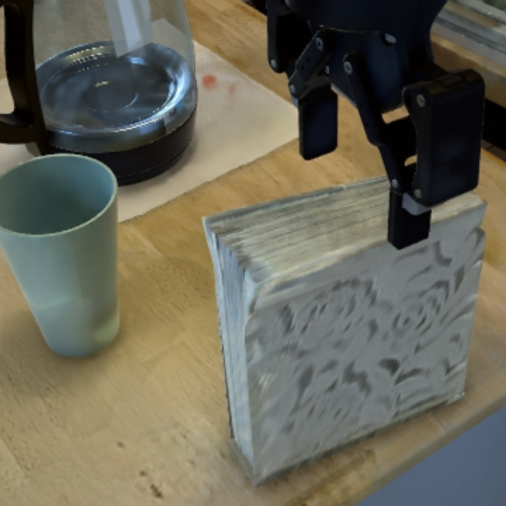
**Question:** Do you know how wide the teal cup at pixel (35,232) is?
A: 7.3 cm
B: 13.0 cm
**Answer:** A

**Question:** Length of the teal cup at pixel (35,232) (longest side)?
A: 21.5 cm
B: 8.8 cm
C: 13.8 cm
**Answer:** C

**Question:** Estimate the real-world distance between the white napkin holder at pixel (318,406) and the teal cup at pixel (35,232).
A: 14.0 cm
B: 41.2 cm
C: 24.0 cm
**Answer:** C

